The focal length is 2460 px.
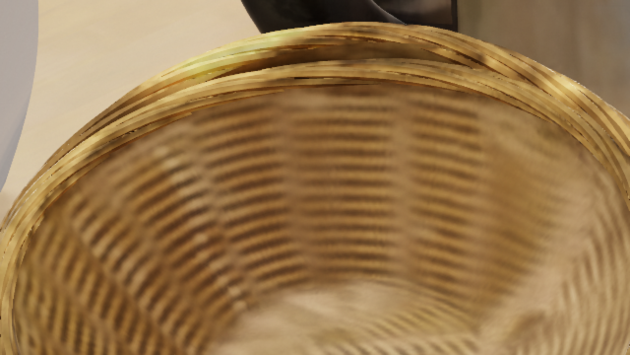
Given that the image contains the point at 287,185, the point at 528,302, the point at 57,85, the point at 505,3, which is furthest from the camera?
the point at 57,85

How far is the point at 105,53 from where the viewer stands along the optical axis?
3.007ft

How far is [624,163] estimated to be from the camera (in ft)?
2.132

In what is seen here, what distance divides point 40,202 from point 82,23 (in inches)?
11.87

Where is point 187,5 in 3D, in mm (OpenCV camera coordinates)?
(-49, -66, 948)

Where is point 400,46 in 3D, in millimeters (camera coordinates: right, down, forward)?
(24, -37, 703)

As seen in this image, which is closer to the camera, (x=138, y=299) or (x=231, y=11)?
(x=138, y=299)

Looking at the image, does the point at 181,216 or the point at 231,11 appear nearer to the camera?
the point at 181,216

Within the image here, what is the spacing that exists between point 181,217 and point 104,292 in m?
0.039

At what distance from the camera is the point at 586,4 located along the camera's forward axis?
0.772 metres

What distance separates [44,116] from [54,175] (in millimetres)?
219

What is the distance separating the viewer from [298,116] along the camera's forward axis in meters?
0.703

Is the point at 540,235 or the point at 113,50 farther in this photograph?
the point at 113,50

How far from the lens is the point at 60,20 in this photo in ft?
3.112

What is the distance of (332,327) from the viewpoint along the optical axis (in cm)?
66.4

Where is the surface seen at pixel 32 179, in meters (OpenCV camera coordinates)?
(-0.076, 0.001, 0.665)

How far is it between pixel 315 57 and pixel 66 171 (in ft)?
0.287

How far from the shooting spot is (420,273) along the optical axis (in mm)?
684

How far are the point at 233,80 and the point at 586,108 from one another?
0.334ft

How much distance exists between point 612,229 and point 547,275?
2.2 centimetres

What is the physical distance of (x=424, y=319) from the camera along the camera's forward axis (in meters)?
0.665

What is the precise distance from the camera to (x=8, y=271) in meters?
0.625

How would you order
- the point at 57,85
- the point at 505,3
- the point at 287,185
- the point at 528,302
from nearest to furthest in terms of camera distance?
the point at 528,302, the point at 287,185, the point at 505,3, the point at 57,85
